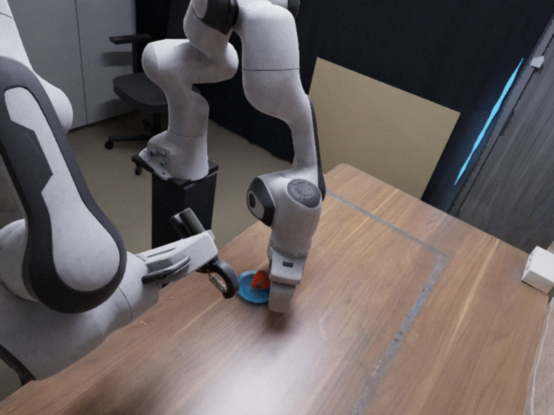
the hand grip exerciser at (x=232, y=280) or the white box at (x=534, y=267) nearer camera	the hand grip exerciser
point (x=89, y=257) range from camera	41.5 cm
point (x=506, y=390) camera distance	89.6 cm
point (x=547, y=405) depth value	75.6 cm
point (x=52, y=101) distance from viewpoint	75.2 cm
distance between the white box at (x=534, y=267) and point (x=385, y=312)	48.4 cm
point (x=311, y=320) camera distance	95.2 cm
